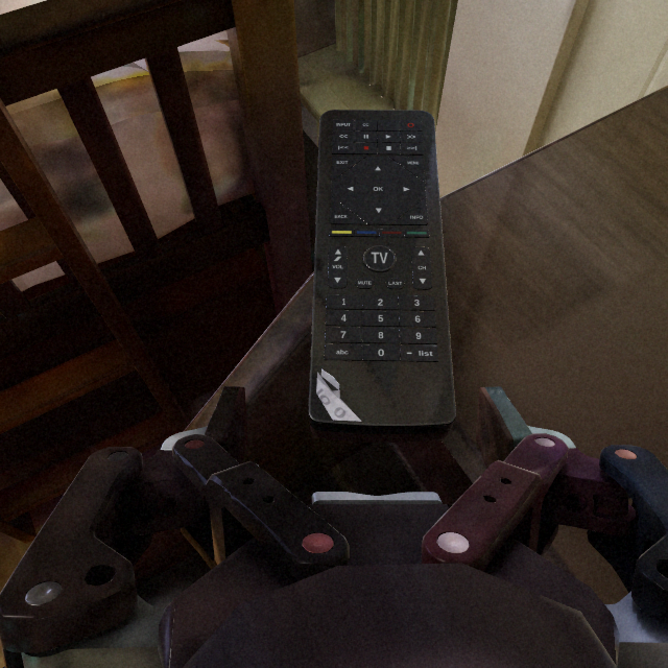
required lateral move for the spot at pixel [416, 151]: right
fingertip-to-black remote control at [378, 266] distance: 6 cm
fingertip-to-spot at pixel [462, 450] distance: 5 cm
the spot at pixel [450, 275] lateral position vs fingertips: right by 4 cm
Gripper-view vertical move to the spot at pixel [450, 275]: up
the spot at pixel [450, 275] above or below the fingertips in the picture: above
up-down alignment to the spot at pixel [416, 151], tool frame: up by 8 cm
